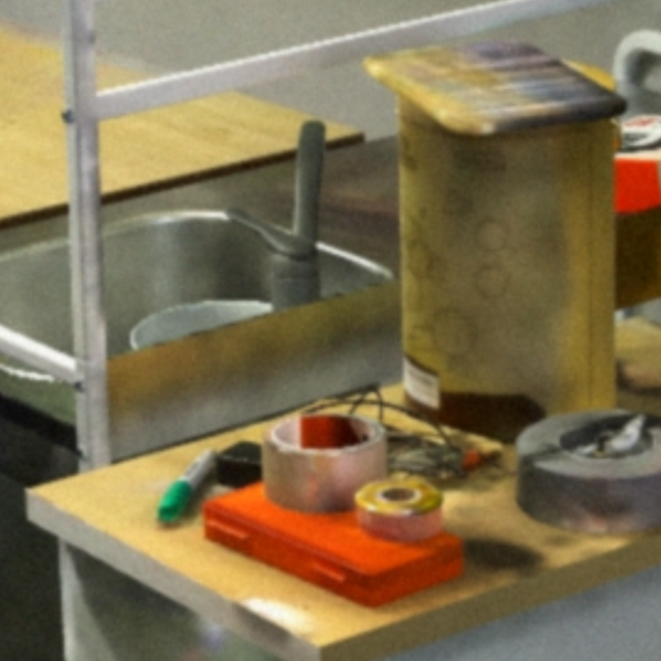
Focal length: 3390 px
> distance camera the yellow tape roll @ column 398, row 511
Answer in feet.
8 feet
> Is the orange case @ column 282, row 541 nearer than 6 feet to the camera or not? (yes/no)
no
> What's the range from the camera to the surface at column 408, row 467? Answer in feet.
9 feet
